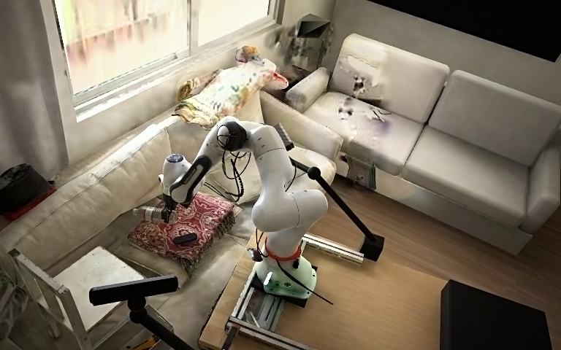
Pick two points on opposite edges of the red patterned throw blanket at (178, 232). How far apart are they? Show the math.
Physical size ~ 40.0 cm
Opposite edges: (160, 257), (207, 195)
Apparent size = sqrt((207 - 160)**2 + (257 - 195)**2) = 78 px
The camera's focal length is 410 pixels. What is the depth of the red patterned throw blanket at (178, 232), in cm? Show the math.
Depth = focal length * physical size / apparent size = 410 * 40.0 / 78 = 210.3 cm
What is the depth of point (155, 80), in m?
2.31
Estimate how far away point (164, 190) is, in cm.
175.3
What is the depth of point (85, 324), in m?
1.41
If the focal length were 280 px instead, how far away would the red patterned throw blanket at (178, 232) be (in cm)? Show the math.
Depth = focal length * physical size / apparent size = 280 * 40.0 / 78 = 143.6 cm
